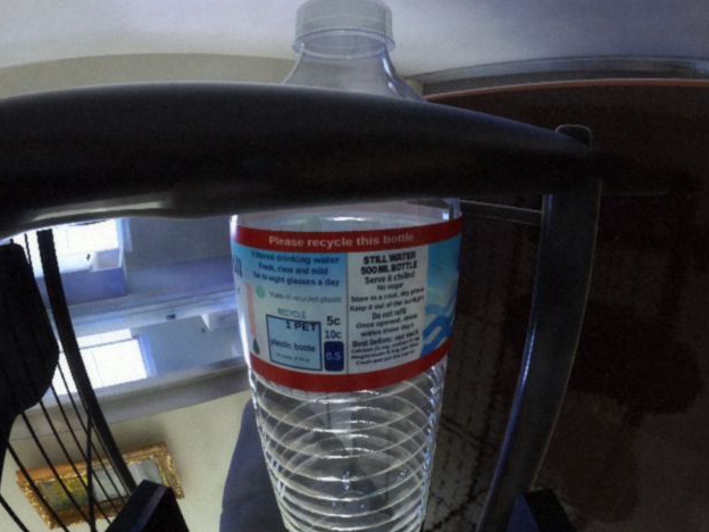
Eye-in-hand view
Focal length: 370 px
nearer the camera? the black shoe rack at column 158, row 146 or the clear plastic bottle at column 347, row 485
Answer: the black shoe rack
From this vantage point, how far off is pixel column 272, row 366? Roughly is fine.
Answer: 3 in
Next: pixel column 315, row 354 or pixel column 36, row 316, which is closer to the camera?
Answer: pixel column 315, row 354
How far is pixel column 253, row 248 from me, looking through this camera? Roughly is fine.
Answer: 3 in
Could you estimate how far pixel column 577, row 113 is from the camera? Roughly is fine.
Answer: 7 in
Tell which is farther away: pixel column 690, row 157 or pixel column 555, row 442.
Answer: pixel column 555, row 442
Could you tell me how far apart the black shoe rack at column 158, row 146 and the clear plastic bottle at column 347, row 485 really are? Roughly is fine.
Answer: 4 in
